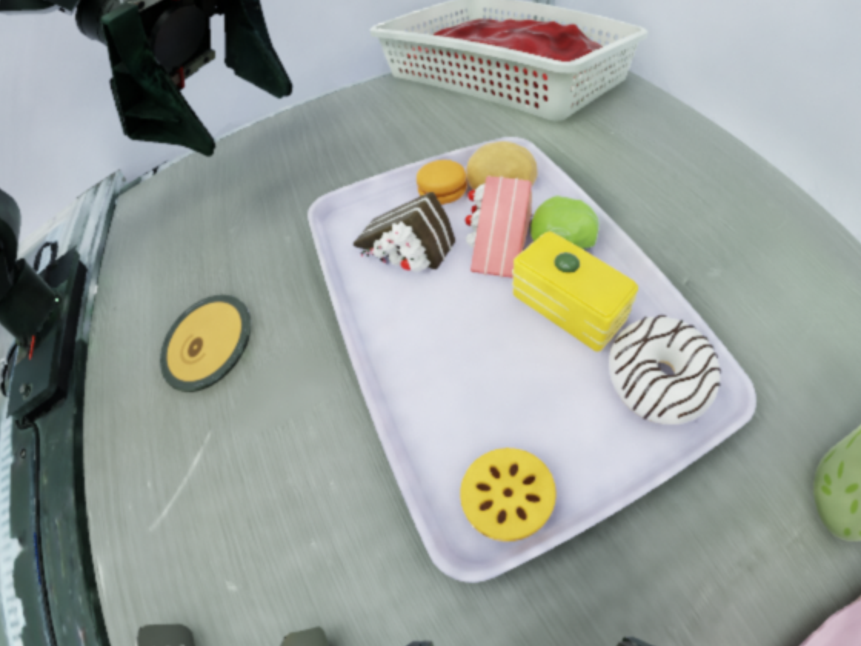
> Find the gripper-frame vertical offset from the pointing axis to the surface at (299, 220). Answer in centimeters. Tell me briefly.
Move the gripper 10.3 cm up.
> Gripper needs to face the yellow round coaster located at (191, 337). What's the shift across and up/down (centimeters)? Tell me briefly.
Shift 23.0 cm left and 2.7 cm up.
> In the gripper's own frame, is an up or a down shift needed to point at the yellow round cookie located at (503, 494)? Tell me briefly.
Move the gripper down.
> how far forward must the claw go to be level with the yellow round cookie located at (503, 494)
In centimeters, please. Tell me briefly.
That'd be 10.2 cm.
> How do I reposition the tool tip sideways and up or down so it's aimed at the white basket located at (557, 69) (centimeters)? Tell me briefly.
Shift 5.4 cm right and 24.2 cm up.
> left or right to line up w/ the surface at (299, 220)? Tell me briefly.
Looks like left.
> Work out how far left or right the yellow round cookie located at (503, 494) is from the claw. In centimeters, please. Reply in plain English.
0.3 cm left to line up with the yellow round cookie located at (503, 494).
